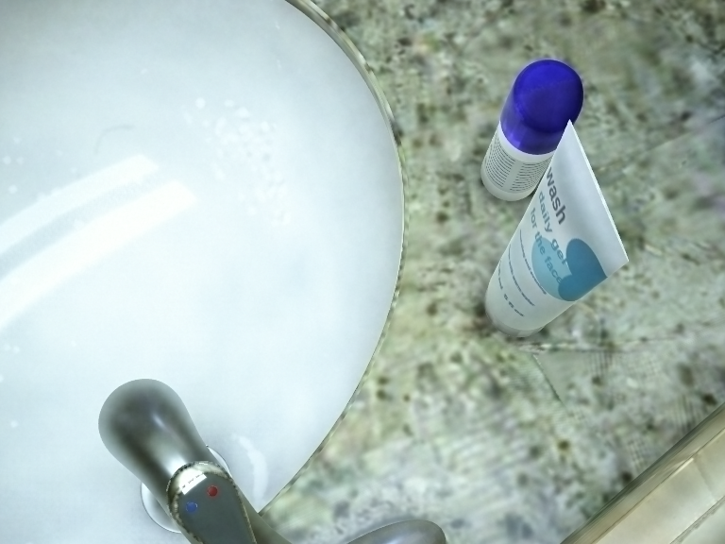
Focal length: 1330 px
Q1. what is distance of the tap handle seen at column 209, row 515 to the camera
A1. around 52.2 cm

Q2. distance from camera to point column 531, row 134?
A2. around 60.8 cm

Q3. how far is point column 352, row 543 from the tap handle seen at column 209, row 515 in real life
A3. around 14.8 cm

